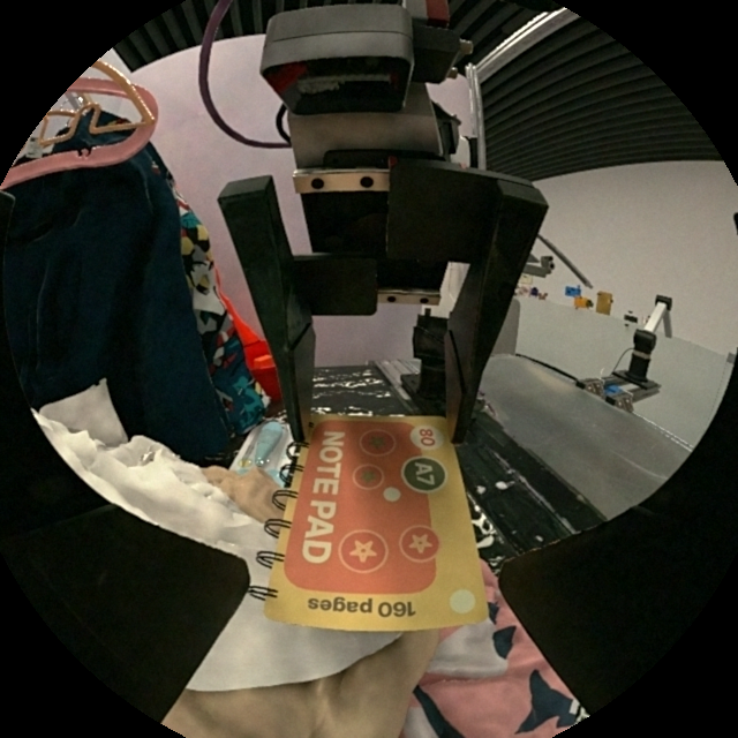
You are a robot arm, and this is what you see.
- sideways offset the pink hanger seen at 145,137 vs gripper
Answer in inches.
= 7.6 to the left
- how far is the spiral notepad off the gripper centerline, left or right in inches?
= 0.2 to the left
- Looking at the wrist camera feed, what's the up/down separation between the pink hanger seen at 145,137 and the gripper's pointing line in inches?
= 10.4 up
- Would the gripper still be short of the spiral notepad after advancing 2 inches in the direction it points?
= No.
- What's the distance between the gripper's fingertips and pixel 143,231 in inches? Just the number.
= 14.2
- Should the TCP slide left or right to align with pixel 532,535?
= right
- from the fingertips, is pixel 147,472 under 4 inches away
= No.
- Please estimate how far the pink hanger seen at 145,137 lies ahead of the gripper tips along its pointing axis. Answer in inches. Just the number.
= 1.9
